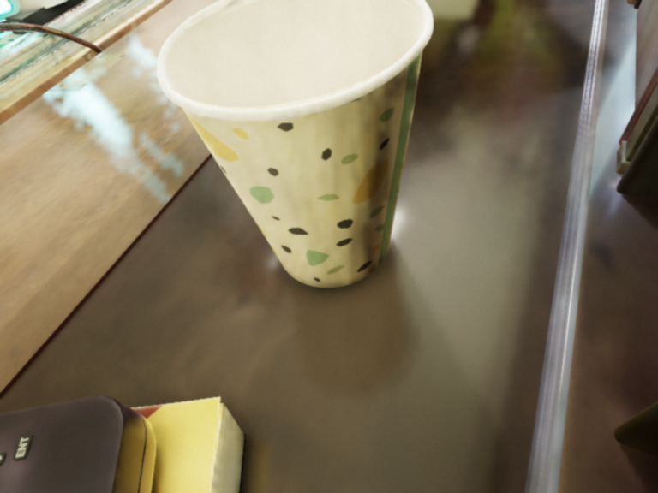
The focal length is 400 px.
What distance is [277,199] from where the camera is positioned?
0.450 feet

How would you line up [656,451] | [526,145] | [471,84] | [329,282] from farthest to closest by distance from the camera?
[471,84] > [526,145] > [329,282] > [656,451]

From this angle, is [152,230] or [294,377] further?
[152,230]

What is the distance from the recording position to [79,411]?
0.387 ft

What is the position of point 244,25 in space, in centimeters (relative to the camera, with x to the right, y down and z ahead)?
(-3.4, -8.8, 15.9)

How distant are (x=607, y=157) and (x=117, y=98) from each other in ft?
1.359

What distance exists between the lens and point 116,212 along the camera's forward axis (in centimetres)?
26.3

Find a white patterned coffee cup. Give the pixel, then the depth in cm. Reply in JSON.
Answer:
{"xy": [312, 191], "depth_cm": 13.2}

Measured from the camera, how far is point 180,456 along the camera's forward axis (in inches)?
5.15

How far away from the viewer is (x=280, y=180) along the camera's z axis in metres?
0.127

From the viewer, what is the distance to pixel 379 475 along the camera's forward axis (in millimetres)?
145

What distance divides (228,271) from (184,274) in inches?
0.97

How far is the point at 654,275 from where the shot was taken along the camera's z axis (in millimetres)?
172

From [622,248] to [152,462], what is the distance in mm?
207

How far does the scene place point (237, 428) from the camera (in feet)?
0.501

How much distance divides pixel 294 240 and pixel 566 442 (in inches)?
4.76

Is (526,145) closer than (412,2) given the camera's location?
No

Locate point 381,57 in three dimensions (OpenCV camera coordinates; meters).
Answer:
(0.021, -0.076, 0.161)
